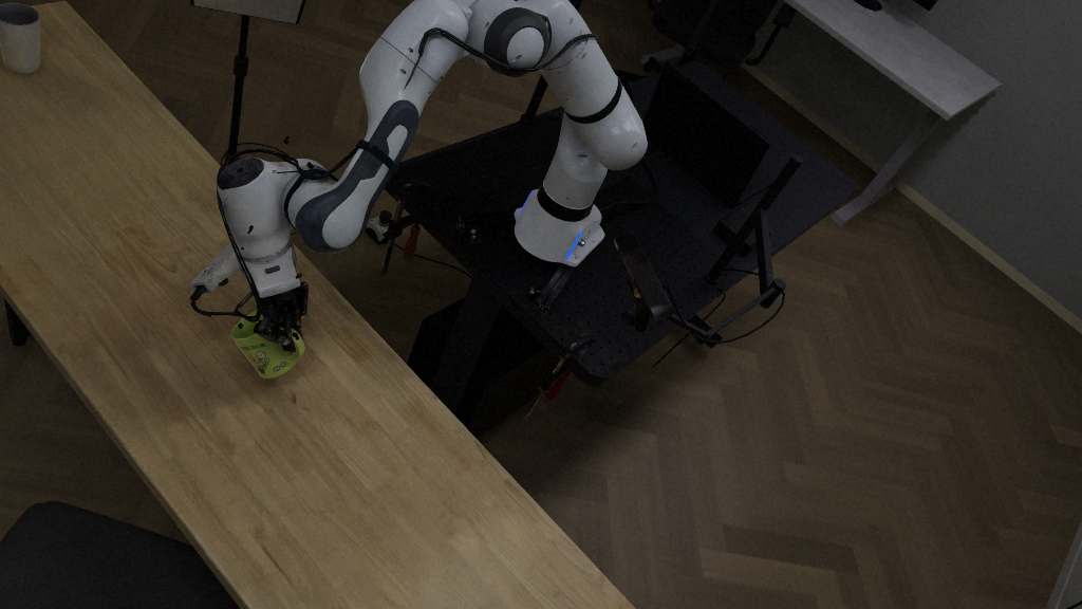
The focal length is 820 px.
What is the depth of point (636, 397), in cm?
275.6
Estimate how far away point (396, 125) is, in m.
1.20
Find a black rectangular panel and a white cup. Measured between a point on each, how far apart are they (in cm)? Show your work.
Black rectangular panel: pixel (694, 132), depth: about 216.7 cm
White cup: pixel (16, 42), depth: about 175.2 cm
Gap in the image plane: about 152.9 cm
Depth gap = 216.7 - 175.2 = 41.5 cm
Distance = sqrt(gap in the image plane^2 + depth gap^2) = sqrt(152.9^2 + 41.5^2) = 158.4 cm
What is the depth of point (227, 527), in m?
1.31
